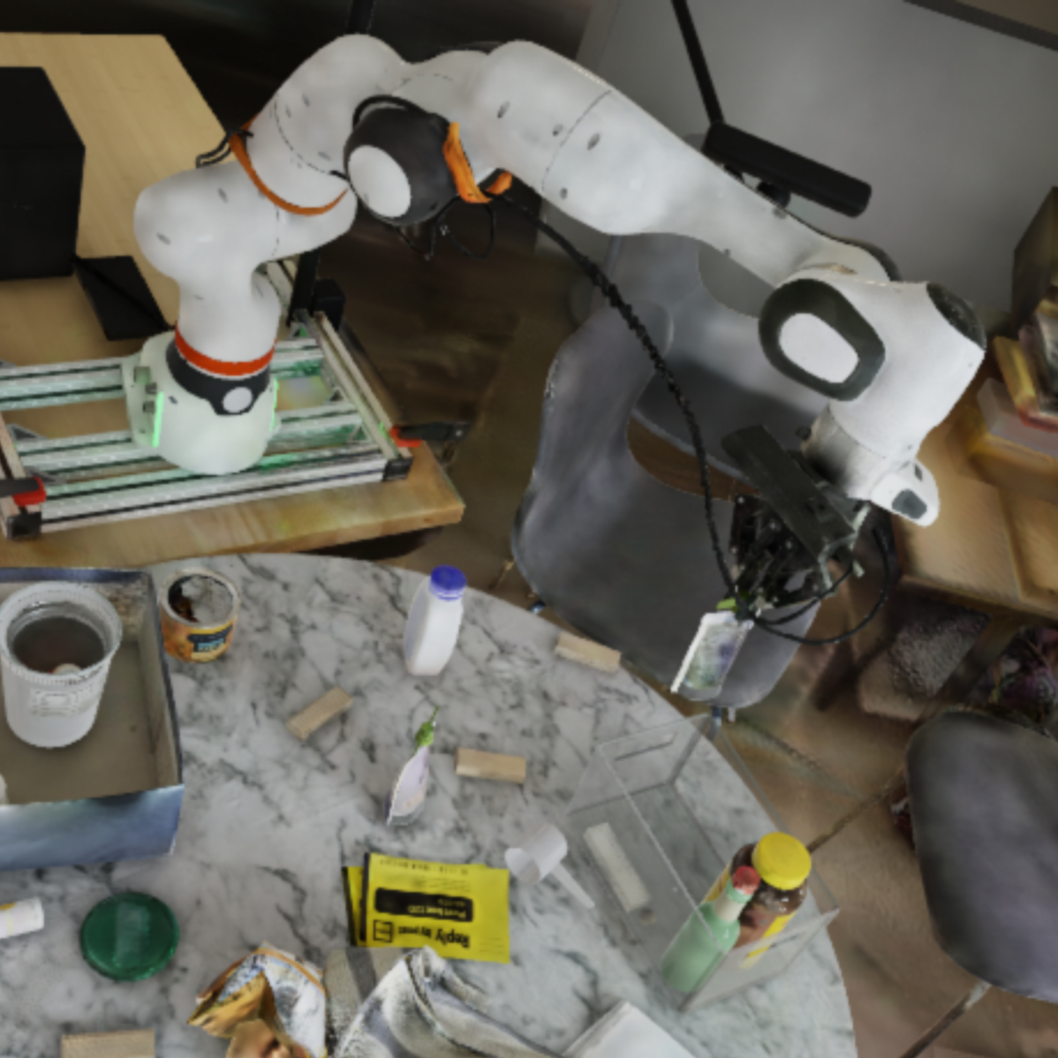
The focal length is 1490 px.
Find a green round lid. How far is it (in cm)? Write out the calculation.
Position in the image: (111, 946)
Edges: (78, 936), (179, 936)
Apparent size = 179 - 78 = 101 px
Actual size ≈ 8.9 cm
Depth = focal length * actual size / apparent size = 1490 * 8.9 / 101 = 131.3 cm
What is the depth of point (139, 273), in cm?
201.2
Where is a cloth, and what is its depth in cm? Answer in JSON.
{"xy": [383, 1036], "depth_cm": 131.1}
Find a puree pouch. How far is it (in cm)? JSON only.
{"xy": [416, 771], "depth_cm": 148.9}
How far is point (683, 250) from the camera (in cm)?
284.4
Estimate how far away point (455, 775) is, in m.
1.597
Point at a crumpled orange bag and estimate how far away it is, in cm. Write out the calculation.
Position in the image: (291, 992)
Edges: (191, 1023), (327, 1023)
Apparent size = 327 - 191 = 136 px
Actual size ≈ 11.6 cm
Depth = focal length * actual size / apparent size = 1490 * 11.6 / 136 = 127.1 cm
